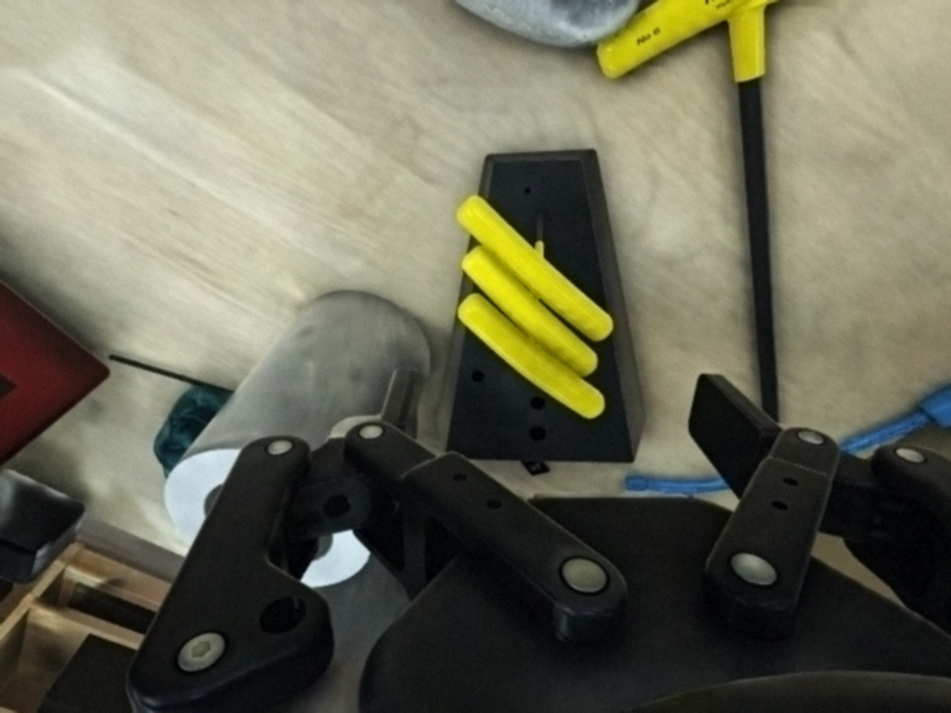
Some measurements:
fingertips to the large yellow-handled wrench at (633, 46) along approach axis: 11.3 centimetres.
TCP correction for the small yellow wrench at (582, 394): Right 2.2 centimetres and down 2.5 centimetres.
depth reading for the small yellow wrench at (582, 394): 21.6 centimetres.
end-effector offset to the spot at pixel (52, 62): Left 25.1 centimetres, up 11.5 centimetres and forward 17.6 centimetres.
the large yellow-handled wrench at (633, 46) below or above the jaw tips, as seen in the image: Above.
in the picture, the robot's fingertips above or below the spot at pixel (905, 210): Below.
